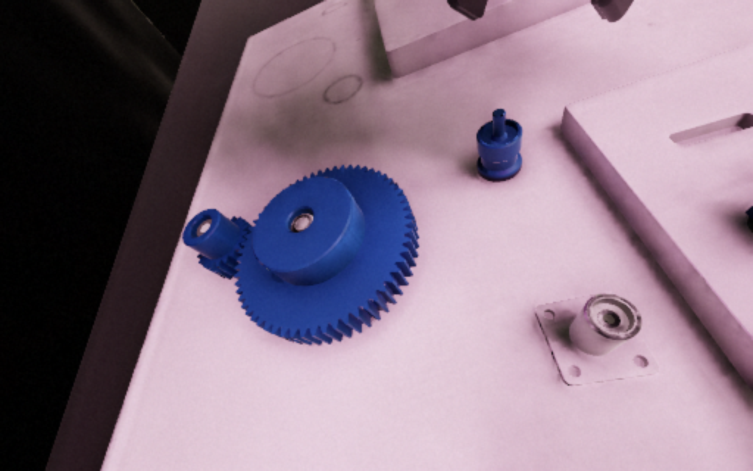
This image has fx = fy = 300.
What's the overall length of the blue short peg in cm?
2.2cm.
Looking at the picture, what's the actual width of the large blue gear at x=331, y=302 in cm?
5.9cm.
